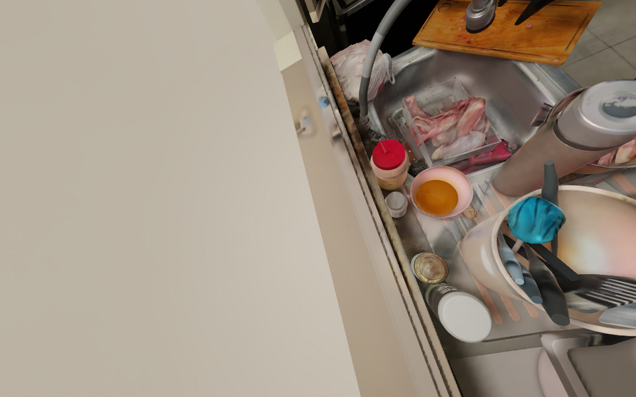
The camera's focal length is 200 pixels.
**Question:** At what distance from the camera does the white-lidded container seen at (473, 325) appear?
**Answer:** 27.4cm

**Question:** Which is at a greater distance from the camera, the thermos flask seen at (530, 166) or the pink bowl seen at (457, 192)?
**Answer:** the pink bowl

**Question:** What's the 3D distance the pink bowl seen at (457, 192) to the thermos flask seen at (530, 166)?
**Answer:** 14.9cm

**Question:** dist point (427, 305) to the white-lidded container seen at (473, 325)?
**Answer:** 18.5cm

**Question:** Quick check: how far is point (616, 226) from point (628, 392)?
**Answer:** 20.8cm

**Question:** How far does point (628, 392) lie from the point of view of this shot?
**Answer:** 25.0cm

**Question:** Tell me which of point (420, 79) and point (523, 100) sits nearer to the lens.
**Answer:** point (523, 100)

